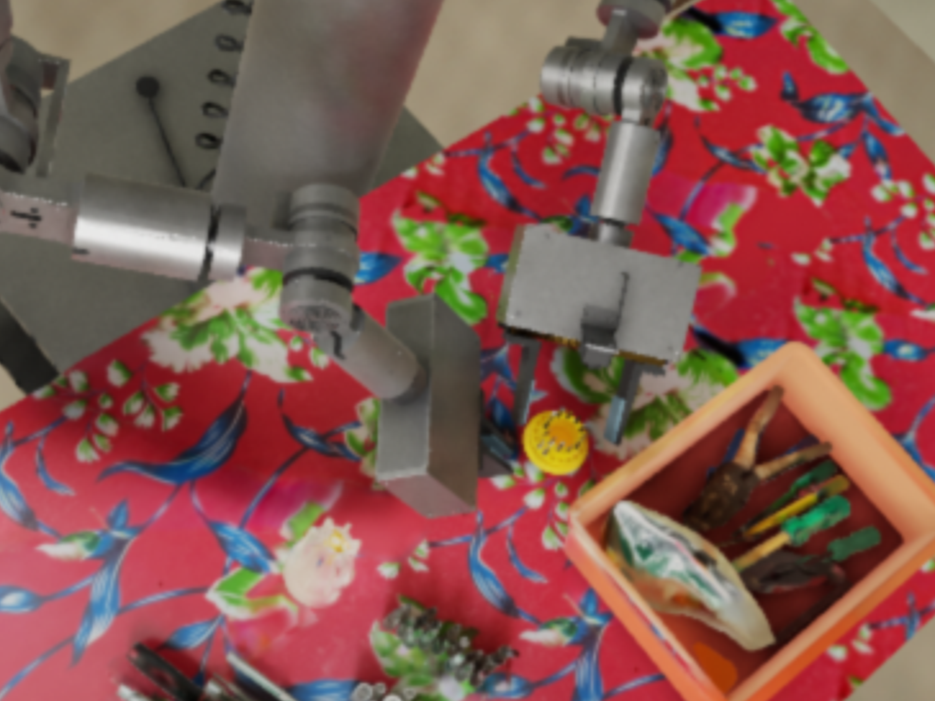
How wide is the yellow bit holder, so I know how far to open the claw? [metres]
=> Approx. 0.05 m.
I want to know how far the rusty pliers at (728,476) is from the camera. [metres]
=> Approx. 1.33 m.
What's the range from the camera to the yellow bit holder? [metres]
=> Approx. 1.33 m.
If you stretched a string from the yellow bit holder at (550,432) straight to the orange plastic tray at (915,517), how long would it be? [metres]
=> Approx. 0.32 m.
